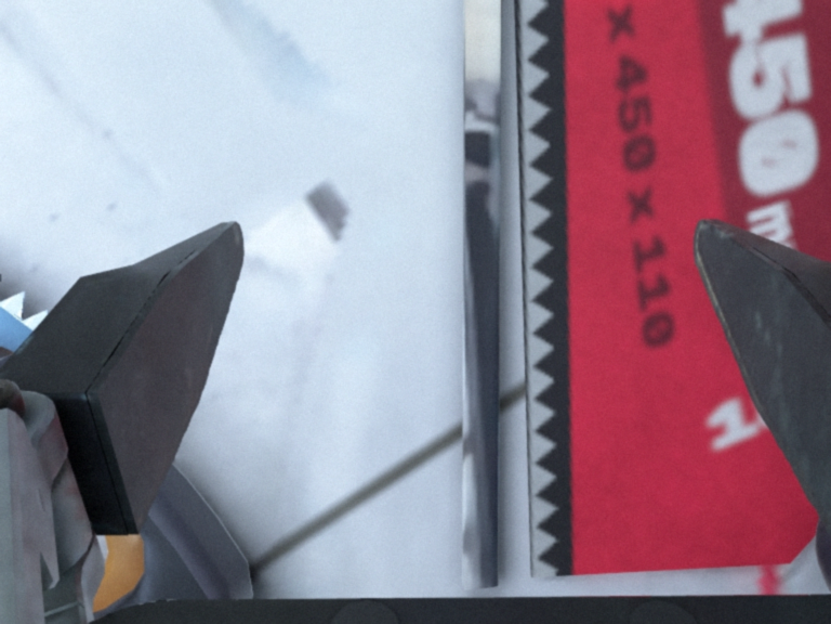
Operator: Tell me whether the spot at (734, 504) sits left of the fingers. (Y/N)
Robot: N
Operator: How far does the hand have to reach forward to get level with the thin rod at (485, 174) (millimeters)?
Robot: about 59mm
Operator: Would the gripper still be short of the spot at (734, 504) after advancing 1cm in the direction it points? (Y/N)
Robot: Y
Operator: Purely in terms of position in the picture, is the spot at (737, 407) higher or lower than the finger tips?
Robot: lower
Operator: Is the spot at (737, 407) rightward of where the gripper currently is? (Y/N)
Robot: Y
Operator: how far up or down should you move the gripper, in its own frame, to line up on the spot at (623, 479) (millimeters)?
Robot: down by 82mm
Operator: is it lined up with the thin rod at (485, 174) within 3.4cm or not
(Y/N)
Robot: Y
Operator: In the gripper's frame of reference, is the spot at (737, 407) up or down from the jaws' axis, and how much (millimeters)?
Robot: down by 65mm
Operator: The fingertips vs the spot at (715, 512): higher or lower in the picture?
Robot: higher
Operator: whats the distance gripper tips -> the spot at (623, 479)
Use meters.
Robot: about 0.096m
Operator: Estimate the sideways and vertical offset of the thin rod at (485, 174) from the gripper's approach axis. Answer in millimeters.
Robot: right by 7mm, then down by 12mm
